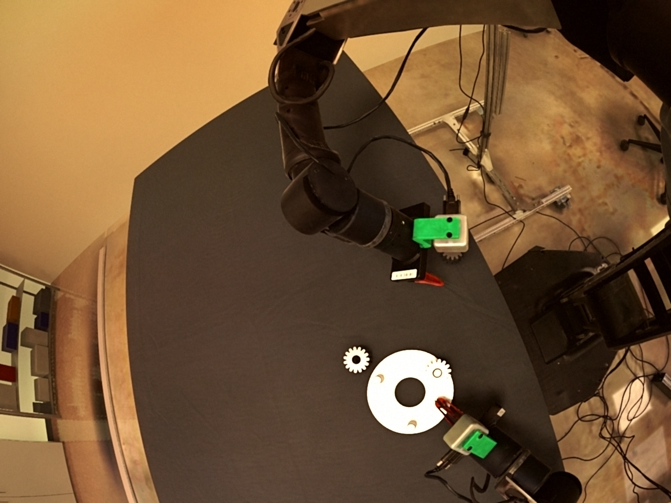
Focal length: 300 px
Distance from camera: which is greater, point column 617, row 194 or the grey gear at column 432, row 366?
Point column 617, row 194

Work out how far point column 625, row 146 is from the grey gear at column 432, row 366.
1958 millimeters

How far does the camera sit from point column 182, row 501?
465 millimeters

Camera distance of point column 636, row 202?
1066 millimeters

Would you say point column 309, row 320 is behind point column 365, row 399, depth-wise, from the camera's view? (Y/N)
Y

